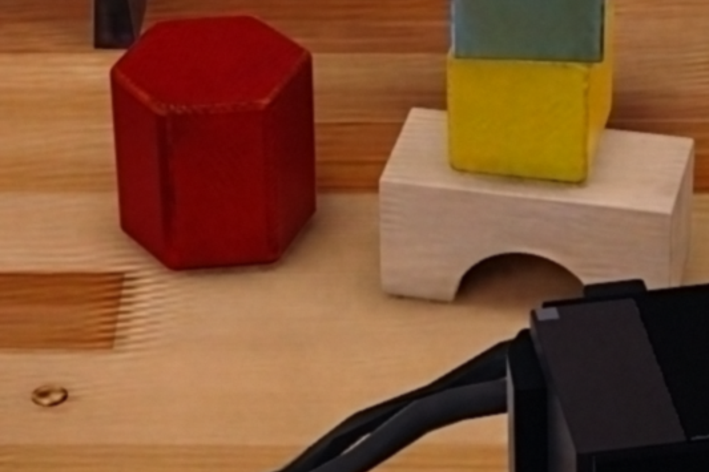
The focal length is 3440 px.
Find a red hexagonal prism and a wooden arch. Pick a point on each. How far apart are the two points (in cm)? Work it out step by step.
Red hexagonal prism: pixel (216, 89), depth: about 70.8 cm
Wooden arch: pixel (644, 206), depth: about 69.1 cm
Offset in the image plane: about 9.0 cm
Depth offset = 70.8 - 69.1 = 1.7 cm
Straight-line distance = sqrt(offset in the image plane^2 + depth offset^2) = sqrt(9.0^2 + 1.7^2) = 9.2 cm
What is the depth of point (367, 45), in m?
0.804
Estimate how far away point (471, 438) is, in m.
0.675
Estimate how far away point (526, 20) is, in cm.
67.7
